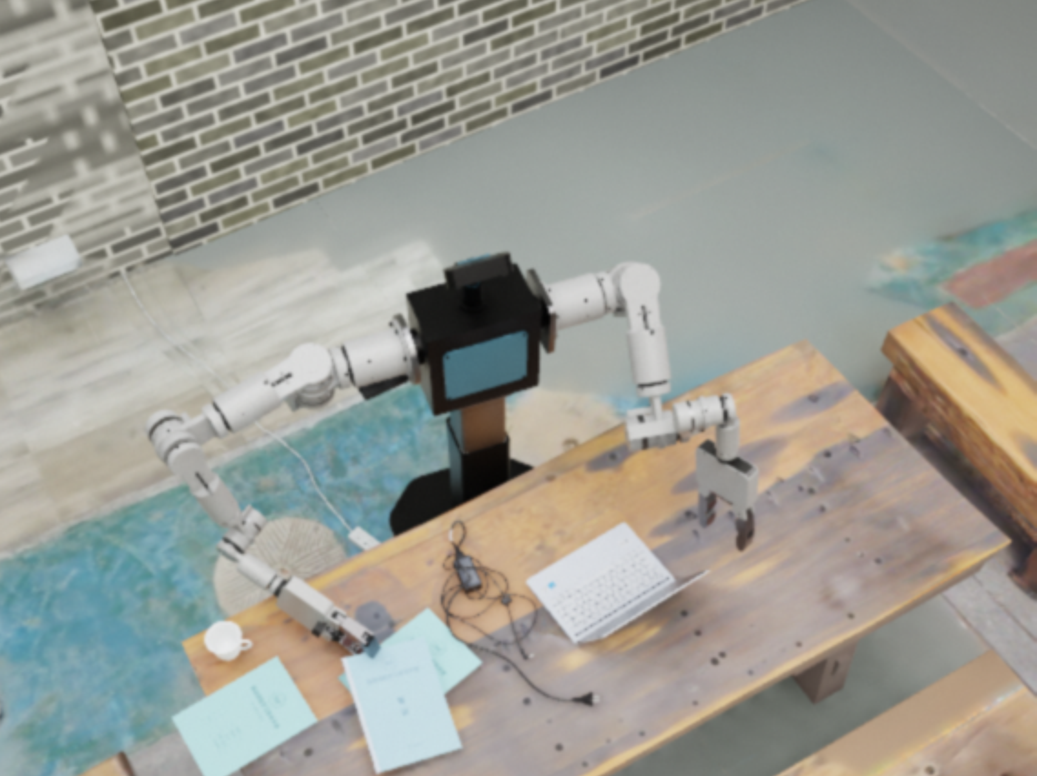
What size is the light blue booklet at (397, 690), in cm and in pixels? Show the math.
Physical size ≈ 29.3 cm
Endpoints: (384, 646), (419, 761)
Size in the image = sqrt((419 - 384)^2 + (761 - 646)^2) = 120 px
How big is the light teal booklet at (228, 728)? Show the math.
Physical size ≈ 28.8 cm
Endpoints: (191, 751), (296, 688)
Size in the image = sqrt((296 - 191)^2 + (751 - 688)^2) = 122 px
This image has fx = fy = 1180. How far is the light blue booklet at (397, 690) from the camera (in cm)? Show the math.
Distance = focal length * physical size / size in the image = 1180 * 29.3 / 120 = 288.1 cm
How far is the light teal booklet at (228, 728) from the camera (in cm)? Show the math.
Distance = focal length * physical size / size in the image = 1180 * 28.8 / 122 = 278.6 cm
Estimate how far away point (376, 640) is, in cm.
285.0
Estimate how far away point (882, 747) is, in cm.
308.0
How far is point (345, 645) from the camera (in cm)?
291.0
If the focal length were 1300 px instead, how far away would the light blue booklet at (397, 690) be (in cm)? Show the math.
Distance = focal length * physical size / size in the image = 1300 * 29.3 / 120 = 317.4 cm
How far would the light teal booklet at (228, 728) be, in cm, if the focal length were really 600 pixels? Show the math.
Distance = focal length * physical size / size in the image = 600 * 28.8 / 122 = 141.6 cm
